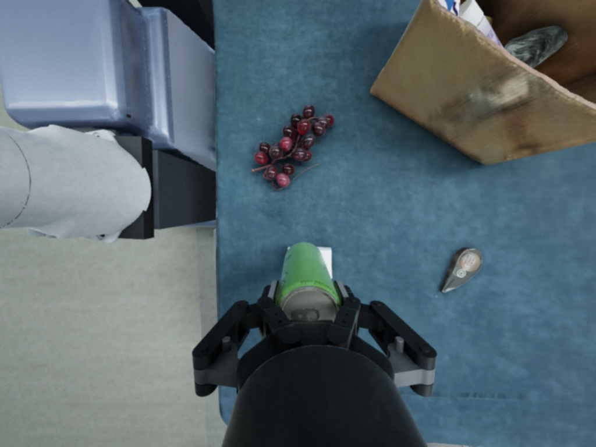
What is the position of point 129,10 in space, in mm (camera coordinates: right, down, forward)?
(-283, -357, 338)

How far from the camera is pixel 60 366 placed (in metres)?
1.247

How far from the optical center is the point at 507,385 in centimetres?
36.7

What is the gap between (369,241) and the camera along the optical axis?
352 millimetres

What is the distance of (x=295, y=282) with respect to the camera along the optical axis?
0.559 ft

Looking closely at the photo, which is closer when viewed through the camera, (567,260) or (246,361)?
(246,361)

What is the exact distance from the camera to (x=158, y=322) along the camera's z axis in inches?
47.10

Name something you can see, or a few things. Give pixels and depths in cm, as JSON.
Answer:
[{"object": "teardrop shaped correction tape", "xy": [467, 268], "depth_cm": 33.8}, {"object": "red grapes", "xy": [304, 128], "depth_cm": 29.1}]

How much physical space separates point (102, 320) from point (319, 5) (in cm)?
176.5

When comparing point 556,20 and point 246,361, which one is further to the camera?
point 556,20

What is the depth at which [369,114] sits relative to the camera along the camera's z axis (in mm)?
333

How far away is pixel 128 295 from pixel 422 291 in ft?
4.942

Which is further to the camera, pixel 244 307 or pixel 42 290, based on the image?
pixel 42 290

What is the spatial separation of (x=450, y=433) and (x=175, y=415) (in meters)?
1.578

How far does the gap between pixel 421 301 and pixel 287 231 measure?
269 mm

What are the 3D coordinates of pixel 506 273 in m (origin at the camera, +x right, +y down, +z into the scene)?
(0.361, 0.086, 0.348)

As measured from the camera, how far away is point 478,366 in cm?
36.6

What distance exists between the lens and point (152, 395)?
4.077 feet
